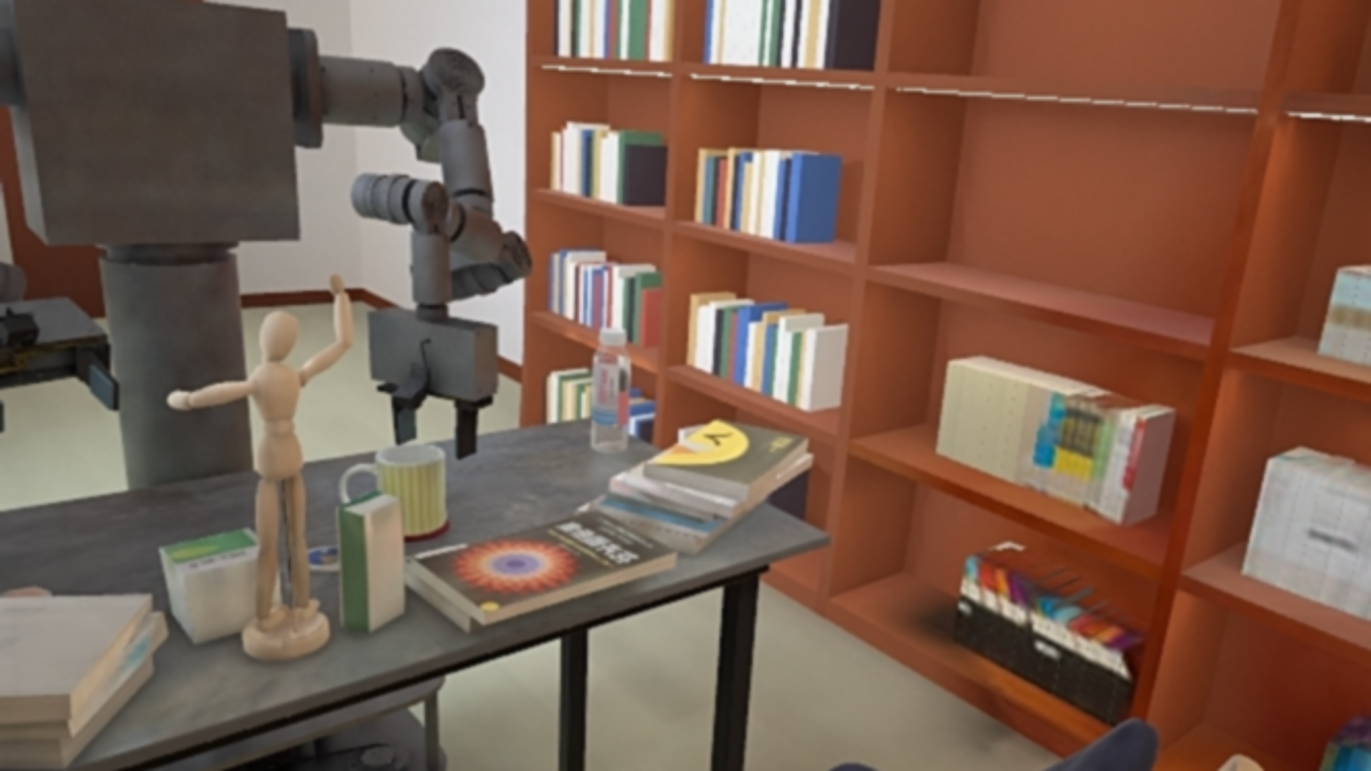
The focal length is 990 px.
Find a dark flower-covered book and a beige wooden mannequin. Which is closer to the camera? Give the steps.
Dark flower-covered book: at (510, 567), depth: about 106.2 cm
Beige wooden mannequin: at (262, 384), depth: about 88.1 cm
Comparison: 88.1 < 106.2
Closer: beige wooden mannequin
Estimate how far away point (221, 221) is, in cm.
127.7
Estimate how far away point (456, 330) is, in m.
1.120
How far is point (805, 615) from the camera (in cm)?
265.5
